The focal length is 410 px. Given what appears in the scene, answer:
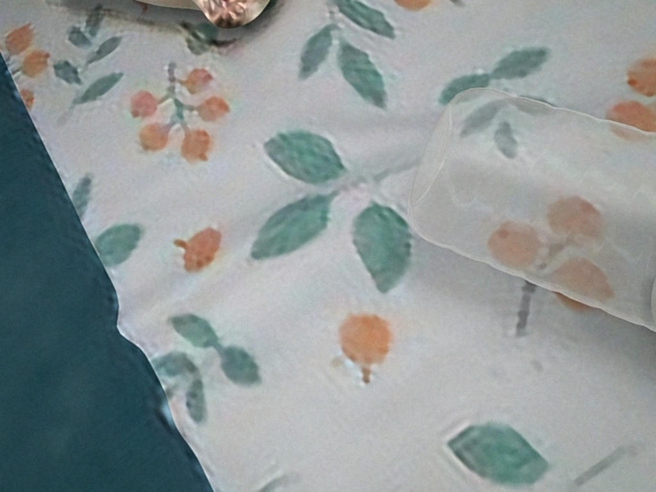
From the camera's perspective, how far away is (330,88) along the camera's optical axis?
0.223m

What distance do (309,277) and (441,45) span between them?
0.461ft

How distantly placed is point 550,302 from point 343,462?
0.365 ft

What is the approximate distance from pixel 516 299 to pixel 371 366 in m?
0.069

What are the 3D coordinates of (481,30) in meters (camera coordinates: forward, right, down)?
(0.213, 0.080, -0.112)

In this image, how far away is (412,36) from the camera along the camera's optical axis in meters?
0.221

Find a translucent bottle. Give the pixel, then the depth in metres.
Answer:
(505, 186), 0.128 metres

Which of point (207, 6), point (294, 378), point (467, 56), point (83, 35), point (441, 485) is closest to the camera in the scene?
point (441, 485)

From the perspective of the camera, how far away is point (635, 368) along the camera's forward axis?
0.161 meters

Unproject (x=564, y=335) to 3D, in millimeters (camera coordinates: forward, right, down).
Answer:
(169, 98, 37)

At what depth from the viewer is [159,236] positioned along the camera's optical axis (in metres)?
0.220

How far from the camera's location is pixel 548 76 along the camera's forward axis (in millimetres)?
199

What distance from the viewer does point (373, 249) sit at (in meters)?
0.195

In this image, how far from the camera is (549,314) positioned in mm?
172

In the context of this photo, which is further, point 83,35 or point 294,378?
point 83,35

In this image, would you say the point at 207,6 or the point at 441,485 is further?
the point at 207,6

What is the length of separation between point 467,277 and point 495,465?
0.076 m

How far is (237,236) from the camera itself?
0.691 ft
